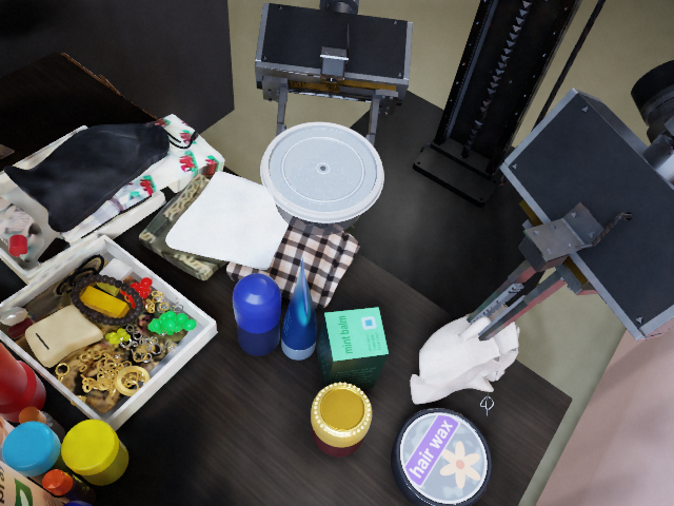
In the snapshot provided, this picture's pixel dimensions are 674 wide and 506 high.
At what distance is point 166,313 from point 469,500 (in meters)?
0.319

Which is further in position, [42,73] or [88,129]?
[42,73]

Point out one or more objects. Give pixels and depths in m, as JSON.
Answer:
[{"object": "black pouch", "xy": [118, 158], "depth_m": 0.613}, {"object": "clear round plastic tub", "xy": [334, 171], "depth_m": 0.530}, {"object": "blue bottle", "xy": [251, 341], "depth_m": 0.525}, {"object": "round tin", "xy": [460, 470], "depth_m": 0.484}, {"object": "small cream block", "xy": [44, 343], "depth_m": 0.509}, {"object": "white patterned pouch", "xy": [170, 168], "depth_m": 0.639}]

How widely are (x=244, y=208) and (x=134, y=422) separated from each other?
0.795ft

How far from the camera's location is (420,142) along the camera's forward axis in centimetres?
122.2

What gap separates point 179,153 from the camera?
0.647 m

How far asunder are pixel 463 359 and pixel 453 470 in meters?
0.097

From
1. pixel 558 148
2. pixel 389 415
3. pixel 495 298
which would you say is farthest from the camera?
pixel 389 415

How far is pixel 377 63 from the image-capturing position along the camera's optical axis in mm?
588

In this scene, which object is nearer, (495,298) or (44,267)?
(495,298)

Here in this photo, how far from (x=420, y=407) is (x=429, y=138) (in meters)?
0.806

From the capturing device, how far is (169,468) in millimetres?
488

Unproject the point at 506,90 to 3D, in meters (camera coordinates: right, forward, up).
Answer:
(0.303, 1.011, 0.291)

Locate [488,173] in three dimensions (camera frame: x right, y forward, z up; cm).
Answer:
(29.8, 111.4, 15.7)

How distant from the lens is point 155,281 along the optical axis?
56.8 centimetres

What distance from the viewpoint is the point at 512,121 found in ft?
3.290

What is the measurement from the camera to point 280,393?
535 mm

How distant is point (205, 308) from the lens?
22.75 inches
